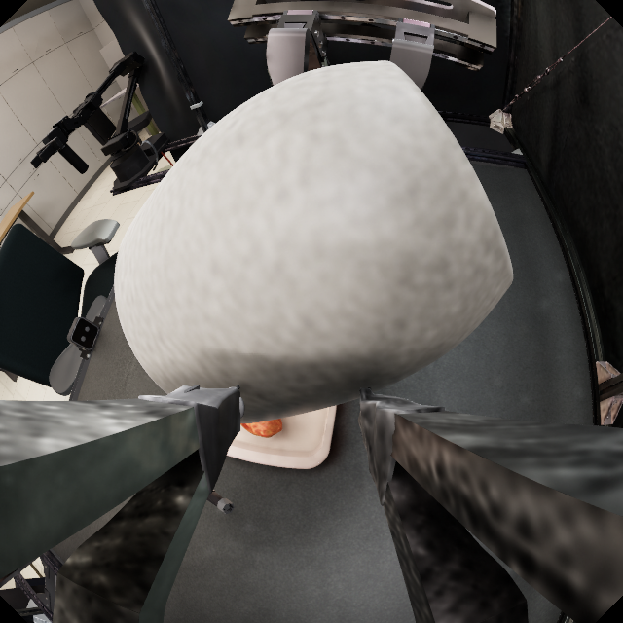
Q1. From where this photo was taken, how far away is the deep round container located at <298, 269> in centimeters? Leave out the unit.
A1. 5.3

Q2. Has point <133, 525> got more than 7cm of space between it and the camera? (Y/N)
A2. N.

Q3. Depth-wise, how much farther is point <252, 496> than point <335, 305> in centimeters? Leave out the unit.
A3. 20.0

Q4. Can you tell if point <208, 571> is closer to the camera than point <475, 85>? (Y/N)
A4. Y.

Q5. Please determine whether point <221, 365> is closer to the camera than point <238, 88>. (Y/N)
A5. Y.

